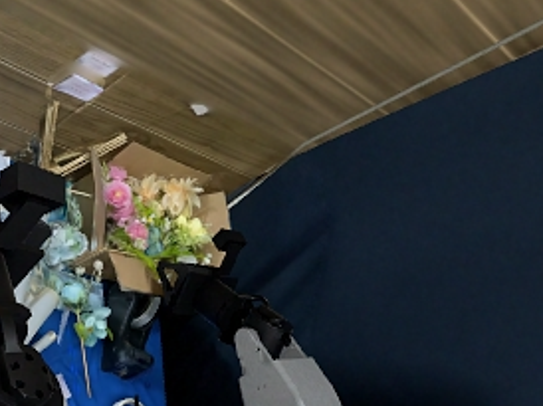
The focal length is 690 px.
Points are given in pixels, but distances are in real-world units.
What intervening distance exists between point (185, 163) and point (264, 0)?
412 millimetres

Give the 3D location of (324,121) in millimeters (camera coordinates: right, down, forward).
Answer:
(82, -138, 1211)

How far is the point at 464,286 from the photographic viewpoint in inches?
43.48

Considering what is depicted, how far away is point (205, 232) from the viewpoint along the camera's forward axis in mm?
1212

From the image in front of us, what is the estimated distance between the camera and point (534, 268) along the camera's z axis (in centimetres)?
105.7

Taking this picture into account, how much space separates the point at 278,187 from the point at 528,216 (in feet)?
1.39

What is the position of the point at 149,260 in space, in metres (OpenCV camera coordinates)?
(-0.208, 0.097, 1.153)

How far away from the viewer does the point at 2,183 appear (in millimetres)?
456

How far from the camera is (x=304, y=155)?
50.77 inches

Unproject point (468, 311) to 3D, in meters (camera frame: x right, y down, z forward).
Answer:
(0.280, 0.160, 1.092)

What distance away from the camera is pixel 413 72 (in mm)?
1129

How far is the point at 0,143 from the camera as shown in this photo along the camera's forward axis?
42.84 inches

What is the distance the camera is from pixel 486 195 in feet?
3.64

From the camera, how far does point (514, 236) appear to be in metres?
1.08
